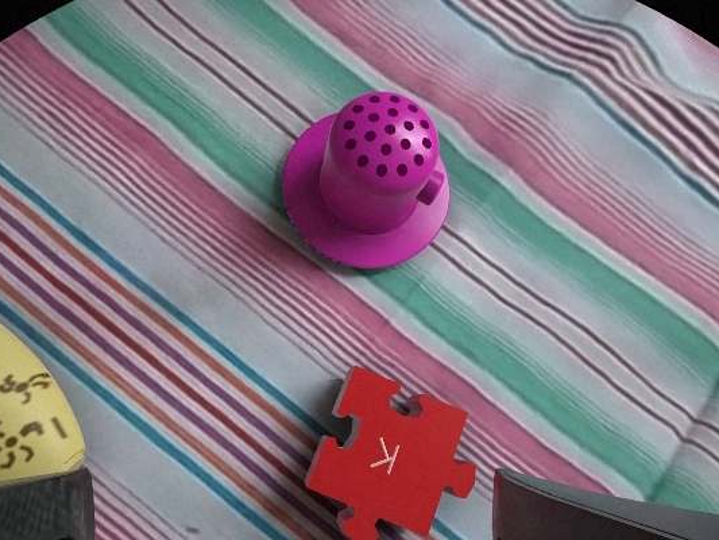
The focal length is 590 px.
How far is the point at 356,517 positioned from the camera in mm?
158

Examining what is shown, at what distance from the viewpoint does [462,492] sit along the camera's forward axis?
0.537 feet

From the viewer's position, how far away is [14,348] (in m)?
0.15

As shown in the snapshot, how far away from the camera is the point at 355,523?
15.8 cm

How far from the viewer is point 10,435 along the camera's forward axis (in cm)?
14.2

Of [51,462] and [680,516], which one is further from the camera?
[51,462]

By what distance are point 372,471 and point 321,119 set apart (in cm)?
11.6

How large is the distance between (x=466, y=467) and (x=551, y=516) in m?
0.10

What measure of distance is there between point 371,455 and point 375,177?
0.08 metres

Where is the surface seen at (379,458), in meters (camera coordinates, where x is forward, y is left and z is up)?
(0.163, -0.006, -0.052)

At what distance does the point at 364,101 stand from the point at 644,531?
136 mm

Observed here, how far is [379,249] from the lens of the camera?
192mm

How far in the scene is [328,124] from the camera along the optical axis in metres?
0.20

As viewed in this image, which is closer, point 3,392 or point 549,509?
point 549,509

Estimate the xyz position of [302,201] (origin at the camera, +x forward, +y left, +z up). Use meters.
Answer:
(0.192, 0.019, 0.022)

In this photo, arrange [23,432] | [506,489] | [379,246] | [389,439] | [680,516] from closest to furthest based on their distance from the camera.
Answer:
[680,516]
[506,489]
[23,432]
[389,439]
[379,246]

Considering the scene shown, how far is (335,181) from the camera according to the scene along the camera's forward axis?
17.1 cm
